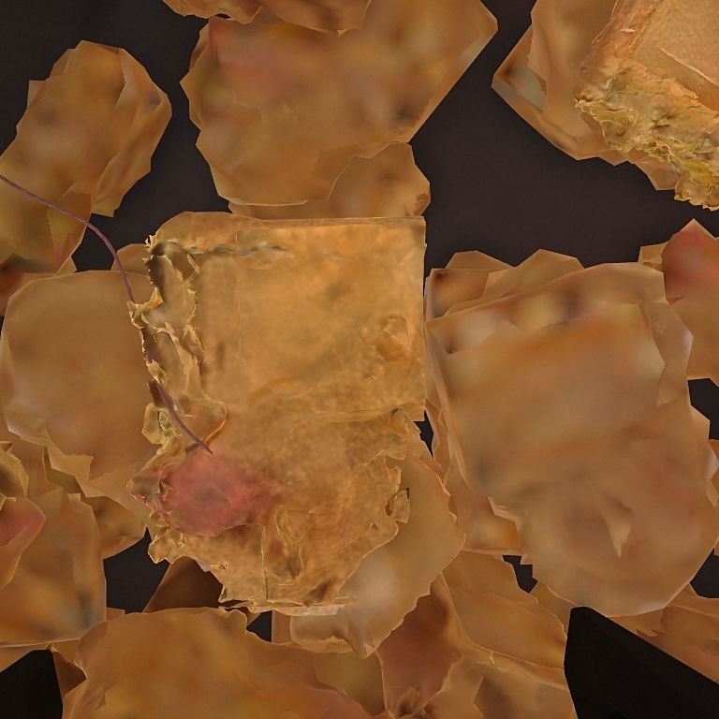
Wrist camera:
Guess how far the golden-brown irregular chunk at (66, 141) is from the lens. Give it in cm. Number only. 19.3
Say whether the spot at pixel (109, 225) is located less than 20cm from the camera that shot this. nope
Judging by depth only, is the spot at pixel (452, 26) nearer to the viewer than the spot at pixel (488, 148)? yep
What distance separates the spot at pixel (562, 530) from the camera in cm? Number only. 18.0
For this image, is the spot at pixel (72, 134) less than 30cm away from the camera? yep
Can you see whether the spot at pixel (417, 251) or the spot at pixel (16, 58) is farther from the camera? spot at pixel (16, 58)
